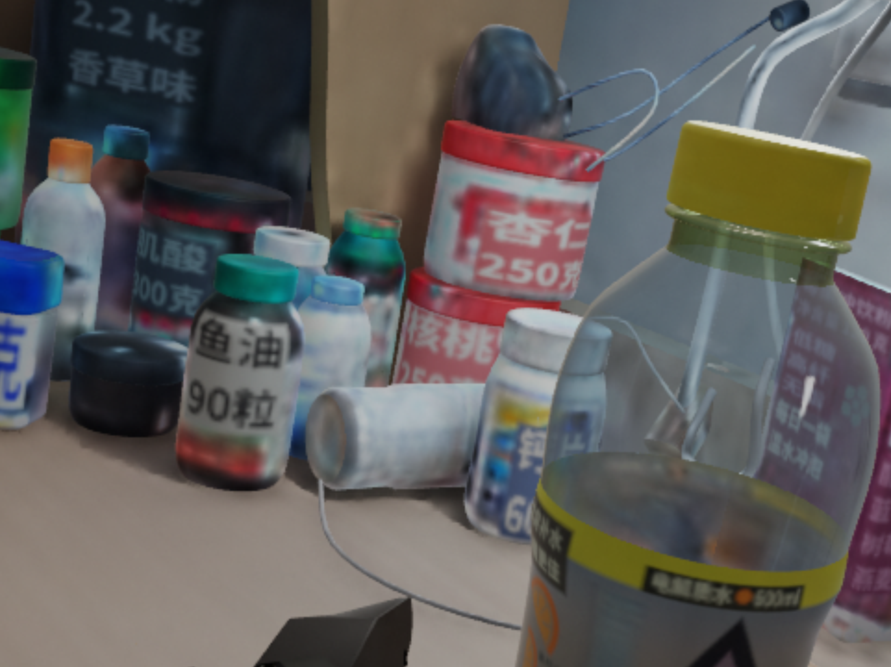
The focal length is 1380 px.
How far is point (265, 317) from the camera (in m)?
0.660
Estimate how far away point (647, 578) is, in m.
0.273
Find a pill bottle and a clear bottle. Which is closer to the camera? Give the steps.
Pill bottle: pixel (223, 432), depth ≈ 66.5 cm
Clear bottle: pixel (688, 378), depth ≈ 26.6 cm
Compare the depths: 26.6 < 66.5
Closer: clear bottle
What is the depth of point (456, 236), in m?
0.805
